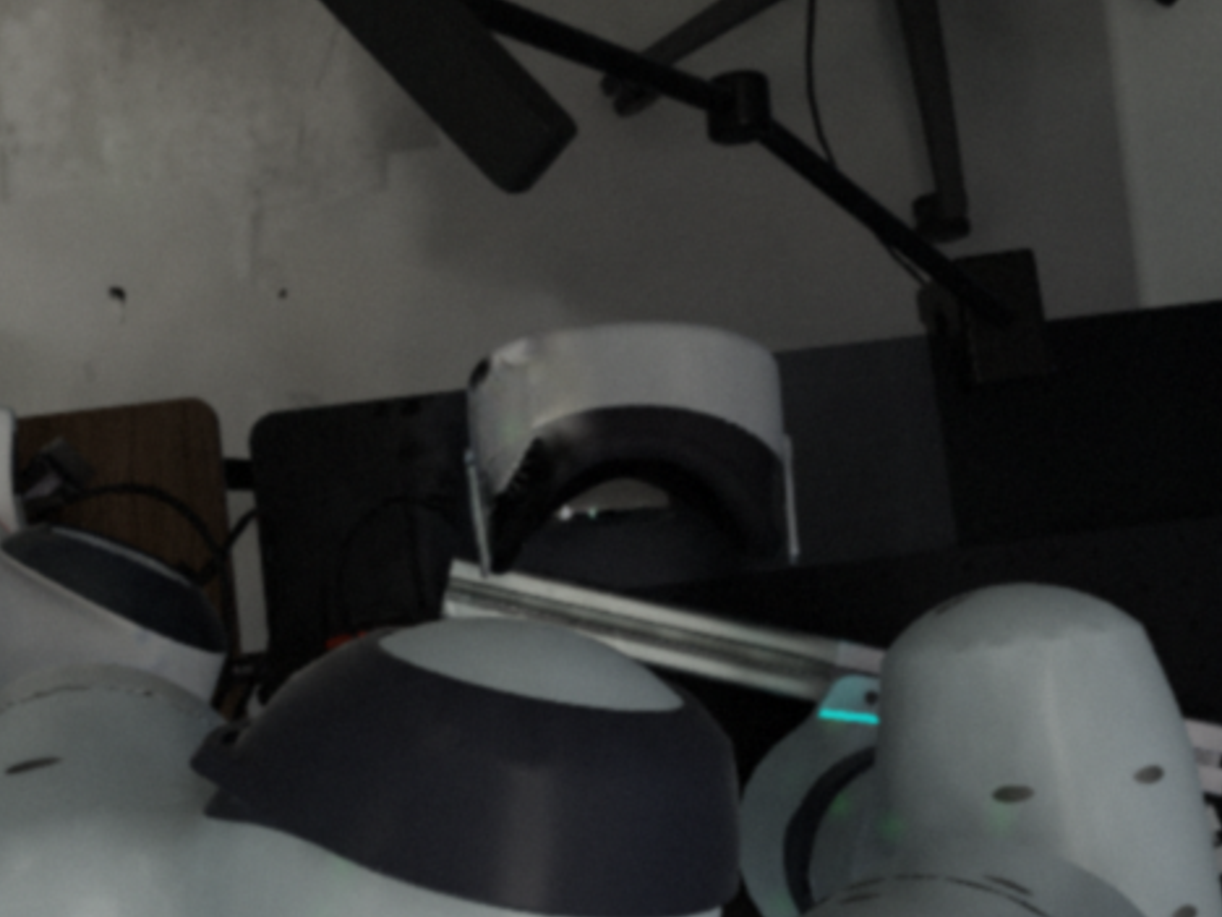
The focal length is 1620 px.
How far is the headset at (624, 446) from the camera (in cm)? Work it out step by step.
True span ~ 17.3 cm
Opposite edges: (465, 454), (787, 438)
Span in the image = sqrt((787 - 465)**2 + (454 - 438)**2) = 322 px
Distance from the camera = focal length * true span / span in the image = 1620 * 17.3 / 322 = 87.0 cm
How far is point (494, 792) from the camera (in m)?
0.31
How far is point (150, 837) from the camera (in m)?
0.38
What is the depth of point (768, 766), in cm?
92.1
